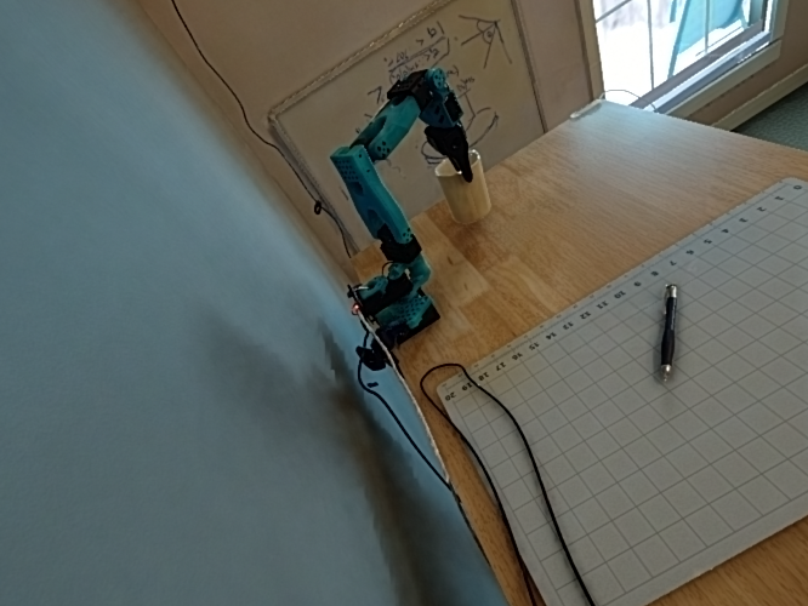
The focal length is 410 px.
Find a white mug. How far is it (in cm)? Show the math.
Location: (472, 210)
Edge pixels: (444, 196), (485, 182)
Size in pixels = sqrt((485 - 444)**2 + (196 - 182)**2) = 43 px
True size ~ 7.3 cm
Distance = focal length * true size / size in pixels = 410 * 7.3 / 43 = 69.6 cm
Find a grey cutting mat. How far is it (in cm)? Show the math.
Location: (659, 452)
Edge pixels: (654, 255), (801, 518)
Size in pixels = sqrt((801 - 654)**2 + (518 - 255)**2) = 301 px
True size ~ 32.0 cm
Distance = focal length * true size / size in pixels = 410 * 32.0 / 301 = 43.6 cm
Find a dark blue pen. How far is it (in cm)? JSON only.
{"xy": [671, 313], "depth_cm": 47.1}
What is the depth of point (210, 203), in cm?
64.8
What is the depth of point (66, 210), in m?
0.320
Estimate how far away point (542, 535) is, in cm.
39.6
